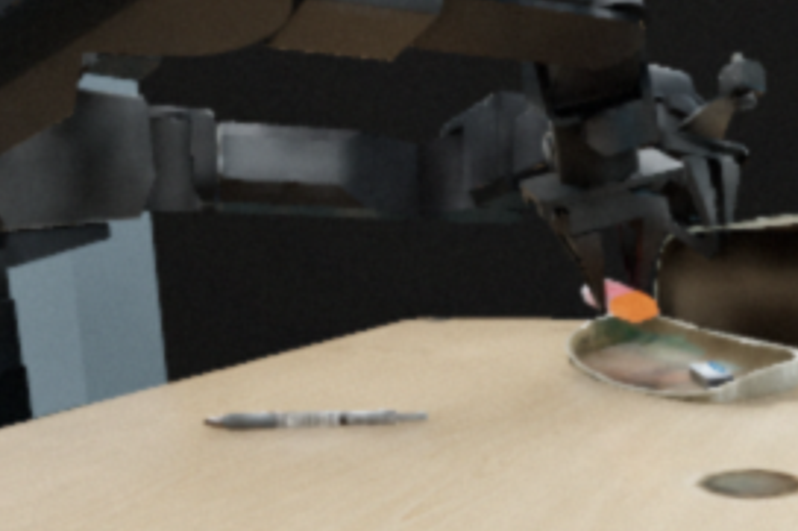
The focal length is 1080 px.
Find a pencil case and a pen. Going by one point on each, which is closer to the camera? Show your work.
Pencil case: at (734, 294), depth ~ 81.6 cm
Pen: at (327, 418), depth ~ 68.4 cm
Depths: 68.4 < 81.6
Closer to the camera: pen
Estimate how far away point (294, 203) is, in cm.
113.8
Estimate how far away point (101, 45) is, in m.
0.547
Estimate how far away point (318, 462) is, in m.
0.603
